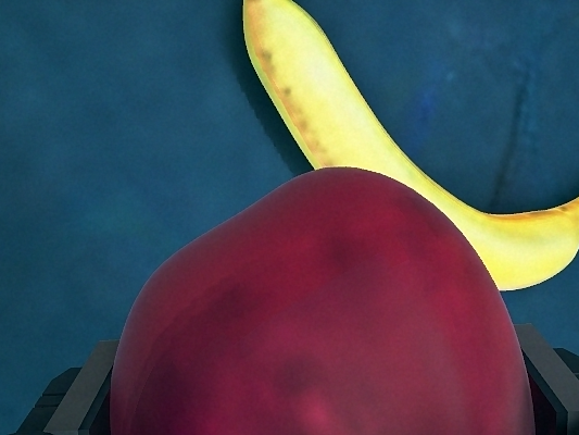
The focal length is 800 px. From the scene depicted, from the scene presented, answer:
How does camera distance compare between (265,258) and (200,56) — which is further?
(200,56)

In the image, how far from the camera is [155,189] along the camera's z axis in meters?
0.32

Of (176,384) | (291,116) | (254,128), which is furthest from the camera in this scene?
(254,128)

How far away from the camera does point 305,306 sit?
0.357ft

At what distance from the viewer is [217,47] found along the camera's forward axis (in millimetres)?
314

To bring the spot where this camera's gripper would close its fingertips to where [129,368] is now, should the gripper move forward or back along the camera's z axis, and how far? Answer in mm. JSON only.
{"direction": "back", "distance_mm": 33}

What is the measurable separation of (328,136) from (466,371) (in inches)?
7.94

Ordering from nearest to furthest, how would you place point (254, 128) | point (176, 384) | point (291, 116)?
point (176, 384) → point (291, 116) → point (254, 128)

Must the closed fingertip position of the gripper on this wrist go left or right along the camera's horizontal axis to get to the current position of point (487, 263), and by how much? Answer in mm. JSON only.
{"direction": "right", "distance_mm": 76}

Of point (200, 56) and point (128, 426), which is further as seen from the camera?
point (200, 56)

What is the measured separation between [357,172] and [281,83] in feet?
0.58

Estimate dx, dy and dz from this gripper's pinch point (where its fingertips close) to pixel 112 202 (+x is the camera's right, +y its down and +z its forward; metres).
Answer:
(-0.074, -0.037, 0.159)

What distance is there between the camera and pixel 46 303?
309 millimetres

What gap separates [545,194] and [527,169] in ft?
0.05

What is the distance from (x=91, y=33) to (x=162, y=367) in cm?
21.6

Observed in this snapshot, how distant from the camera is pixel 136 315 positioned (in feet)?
0.40

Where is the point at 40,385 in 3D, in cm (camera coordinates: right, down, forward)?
(-9.7, 6.6, 31.3)

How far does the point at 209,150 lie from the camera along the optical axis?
319 mm

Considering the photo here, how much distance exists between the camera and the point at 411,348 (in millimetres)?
106

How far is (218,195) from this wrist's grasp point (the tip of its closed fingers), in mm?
179

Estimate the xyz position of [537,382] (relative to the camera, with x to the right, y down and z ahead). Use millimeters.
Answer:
(38, 25, 122)

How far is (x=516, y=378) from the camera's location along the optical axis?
11.5 centimetres

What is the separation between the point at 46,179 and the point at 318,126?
105 millimetres

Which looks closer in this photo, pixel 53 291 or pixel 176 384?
pixel 176 384

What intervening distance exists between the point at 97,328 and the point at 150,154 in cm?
7.2

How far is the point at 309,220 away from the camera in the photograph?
0.12 metres

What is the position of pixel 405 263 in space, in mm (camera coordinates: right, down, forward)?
(16, 6, 110)
